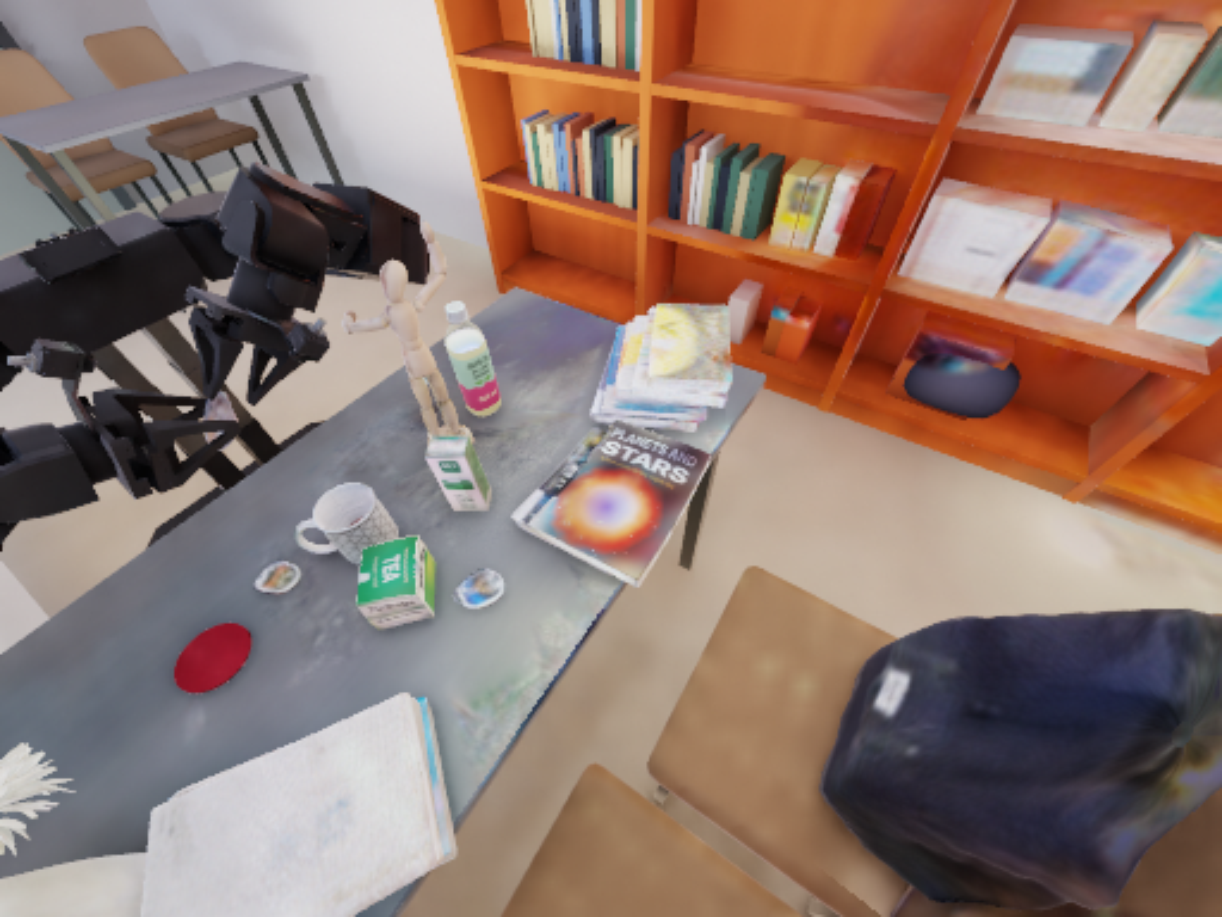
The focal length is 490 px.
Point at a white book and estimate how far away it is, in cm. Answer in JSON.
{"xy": [316, 803], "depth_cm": 44.8}
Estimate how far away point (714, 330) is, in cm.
83.3
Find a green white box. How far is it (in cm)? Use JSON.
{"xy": [392, 564], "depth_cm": 60.8}
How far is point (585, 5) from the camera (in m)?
1.485
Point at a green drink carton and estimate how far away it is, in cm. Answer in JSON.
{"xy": [459, 474], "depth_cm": 67.6}
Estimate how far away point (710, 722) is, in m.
0.822
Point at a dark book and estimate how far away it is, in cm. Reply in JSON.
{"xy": [616, 493], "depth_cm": 69.8}
